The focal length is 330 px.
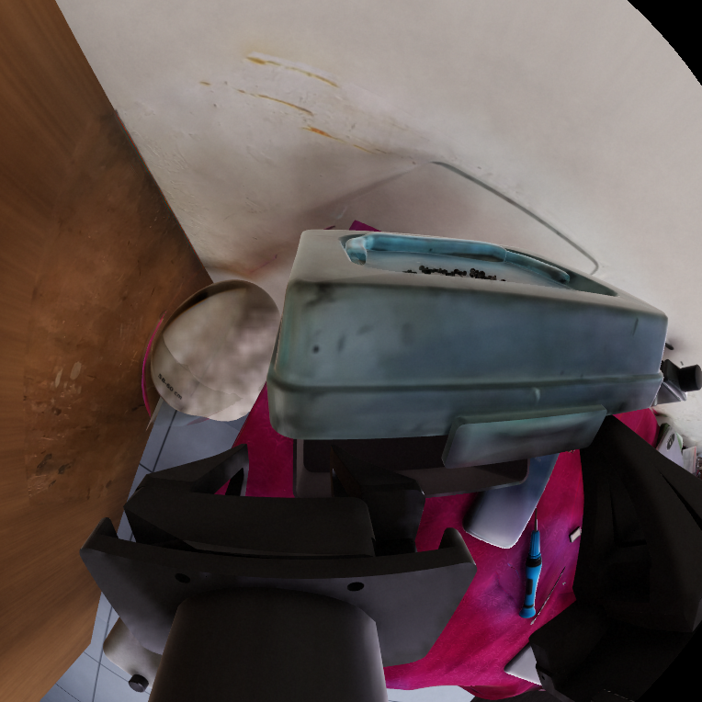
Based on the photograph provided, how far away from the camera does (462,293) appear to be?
6.8 cm

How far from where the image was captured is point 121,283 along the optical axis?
34.6 cm

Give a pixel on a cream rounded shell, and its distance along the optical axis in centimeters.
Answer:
(236, 337), 44.0 centimeters

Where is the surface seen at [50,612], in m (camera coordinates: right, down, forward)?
(-0.542, 0.505, 0.282)

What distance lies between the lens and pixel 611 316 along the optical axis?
76mm

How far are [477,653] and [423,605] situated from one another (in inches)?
12.03

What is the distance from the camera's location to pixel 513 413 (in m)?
0.08

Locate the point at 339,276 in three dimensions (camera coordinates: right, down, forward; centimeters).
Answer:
(-0.2, -1.6, 7.0)

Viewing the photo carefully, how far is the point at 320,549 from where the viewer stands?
0.07 metres

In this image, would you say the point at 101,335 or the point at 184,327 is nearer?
the point at 101,335

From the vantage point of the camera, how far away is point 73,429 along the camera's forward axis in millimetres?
327

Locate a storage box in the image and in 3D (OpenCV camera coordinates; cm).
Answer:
(455, 379), at (2.5, 0.6, 7.5)

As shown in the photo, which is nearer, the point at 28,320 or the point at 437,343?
the point at 437,343

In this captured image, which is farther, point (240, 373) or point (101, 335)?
point (240, 373)

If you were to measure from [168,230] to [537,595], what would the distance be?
65.0 cm

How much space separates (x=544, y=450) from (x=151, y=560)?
107 millimetres

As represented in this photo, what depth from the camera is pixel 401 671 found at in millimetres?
207

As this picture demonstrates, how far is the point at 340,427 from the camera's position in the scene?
7.4cm

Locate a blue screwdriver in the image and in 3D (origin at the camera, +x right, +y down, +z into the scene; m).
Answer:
(532, 559), at (0.173, 0.185, 0.229)

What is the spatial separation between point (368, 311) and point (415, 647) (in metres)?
0.11
